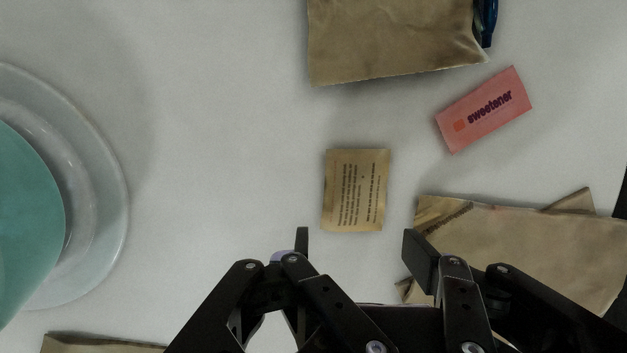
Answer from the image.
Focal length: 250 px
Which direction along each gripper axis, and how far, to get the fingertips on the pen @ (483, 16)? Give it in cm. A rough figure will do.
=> Right 8 cm, then up 14 cm, then forward 2 cm.
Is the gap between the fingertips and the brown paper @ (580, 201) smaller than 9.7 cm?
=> No.
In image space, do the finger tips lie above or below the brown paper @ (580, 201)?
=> Below.
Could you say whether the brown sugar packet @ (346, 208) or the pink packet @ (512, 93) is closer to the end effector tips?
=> The brown sugar packet.
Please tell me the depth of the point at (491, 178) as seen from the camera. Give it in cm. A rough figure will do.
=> Approx. 19 cm.
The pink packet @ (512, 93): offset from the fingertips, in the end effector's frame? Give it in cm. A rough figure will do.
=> Right 11 cm, then up 9 cm, then forward 2 cm.
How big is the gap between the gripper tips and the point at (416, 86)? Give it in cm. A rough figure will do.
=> Approx. 11 cm.
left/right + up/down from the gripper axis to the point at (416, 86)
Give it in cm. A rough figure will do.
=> Right 4 cm, then up 10 cm.
